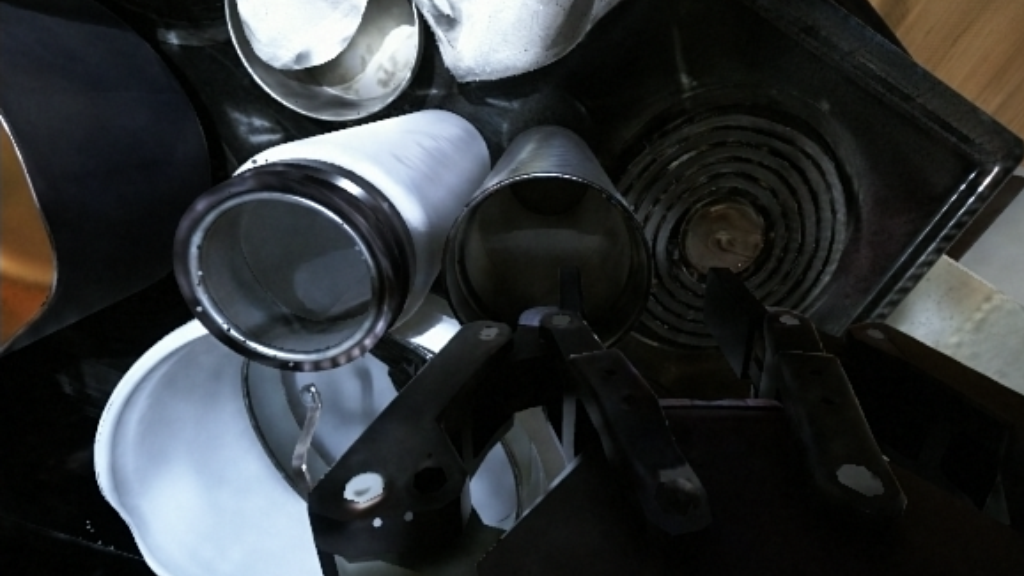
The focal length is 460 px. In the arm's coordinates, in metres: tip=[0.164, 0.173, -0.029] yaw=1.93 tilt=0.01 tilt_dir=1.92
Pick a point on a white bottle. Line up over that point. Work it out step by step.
White bottle: at (342, 240)
Spot straight below the gripper: (630, 265)
Error right in the picture ≈ -0.140 m
Error up in the picture ≈ -0.007 m (as if seen from straight overhead; perspective puts the point's pixel above the landing spot)
Picture right, in the arm's axes = (cos(yaw), sin(yaw)) = (cos(1.93), sin(1.93)) = (-0.352, 0.936)
Picture up, in the arm's axes = (-sin(yaw), cos(yaw)) = (-0.936, -0.352)
Move = error right * picture right + error up * picture up = -0.140 * (-0.352, 0.936) + (-0.007) * (-0.936, -0.352) = (0.056, -0.129) m
New position = tip + move = (0.164, 0.173) + (0.056, -0.129) = (0.220, 0.044) m
Length of the move = sqrt(0.056^2 + (-0.129)^2) = 0.141 m
Already lined up (within 0.02 m)? 0.141 >= 0.02, so no
